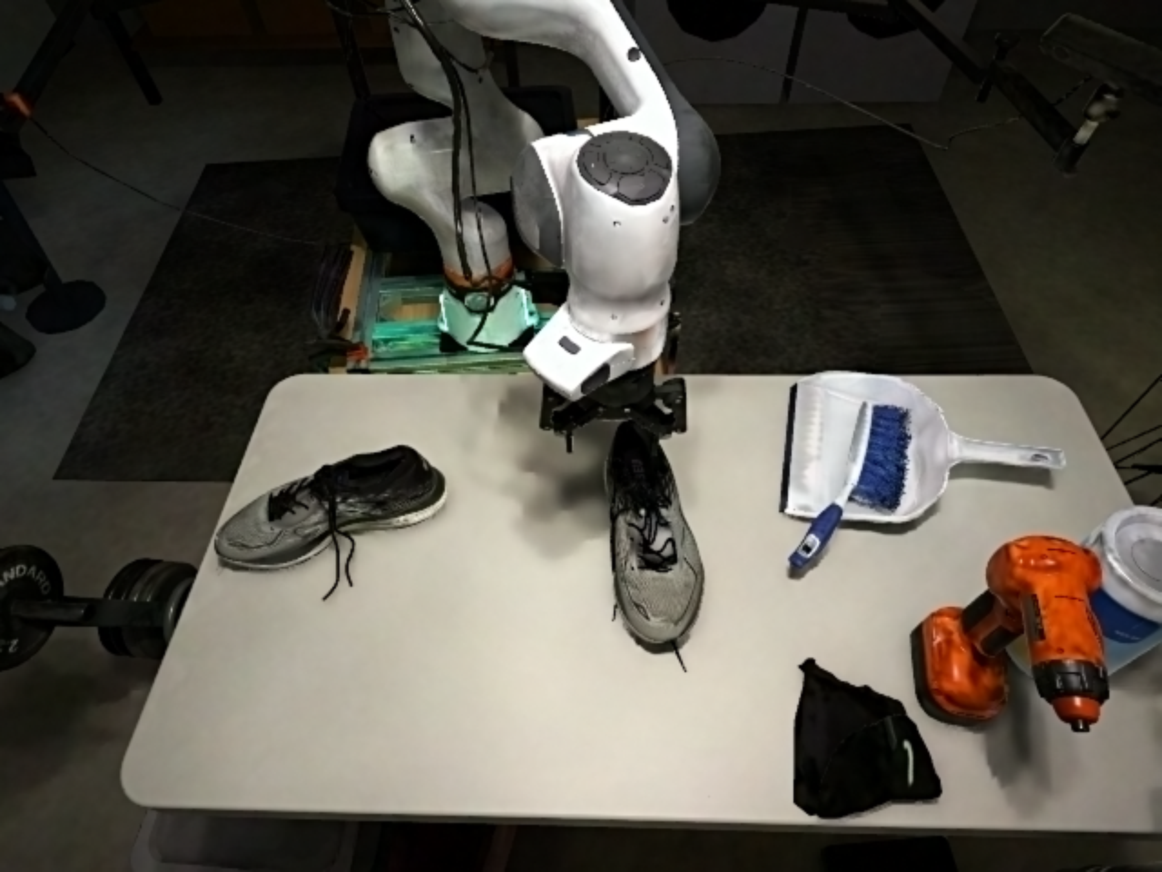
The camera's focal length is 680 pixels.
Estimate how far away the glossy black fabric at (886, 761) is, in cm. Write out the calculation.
Actual span ≈ 11.3 cm
Endpoints: (822, 775), (929, 753)
Span in pixels = √((929 − 822)² + (775 − 753)²) = 109 px
Depth = focal length × actual span / span in pixels = 680 × 11.3 / 109 = 70.5 cm
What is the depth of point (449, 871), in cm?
119.7
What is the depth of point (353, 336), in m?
1.258
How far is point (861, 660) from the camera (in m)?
0.785
